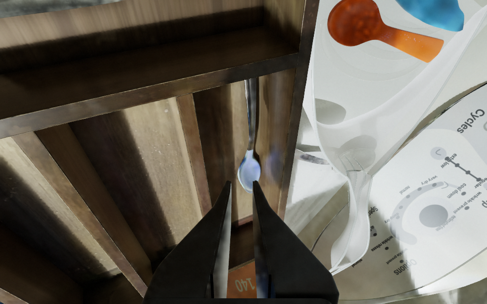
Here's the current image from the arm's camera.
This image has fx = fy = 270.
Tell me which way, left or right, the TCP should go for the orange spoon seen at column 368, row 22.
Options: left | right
right
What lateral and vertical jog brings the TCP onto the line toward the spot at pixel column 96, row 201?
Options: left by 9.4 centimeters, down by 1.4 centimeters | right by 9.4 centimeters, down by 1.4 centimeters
left by 9.4 centimeters, down by 1.4 centimeters
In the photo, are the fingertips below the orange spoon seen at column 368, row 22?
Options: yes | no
yes
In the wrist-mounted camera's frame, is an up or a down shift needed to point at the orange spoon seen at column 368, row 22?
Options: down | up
up
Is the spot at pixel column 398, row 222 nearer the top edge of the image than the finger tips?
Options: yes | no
no
